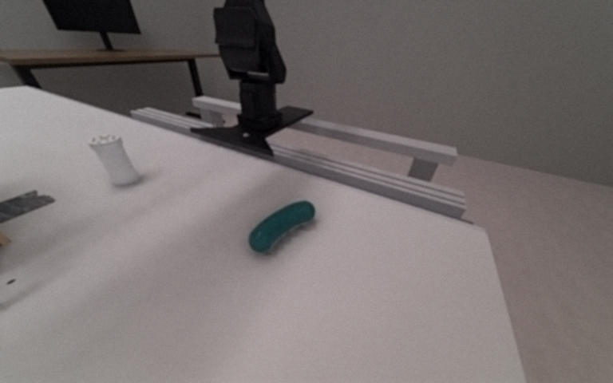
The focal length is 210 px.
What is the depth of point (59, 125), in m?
0.400
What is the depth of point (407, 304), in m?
0.154
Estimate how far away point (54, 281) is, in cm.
15.5
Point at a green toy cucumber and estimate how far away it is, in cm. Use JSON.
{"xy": [287, 217], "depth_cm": 19.2}
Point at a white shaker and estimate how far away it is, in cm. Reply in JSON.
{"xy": [114, 169], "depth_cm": 24.1}
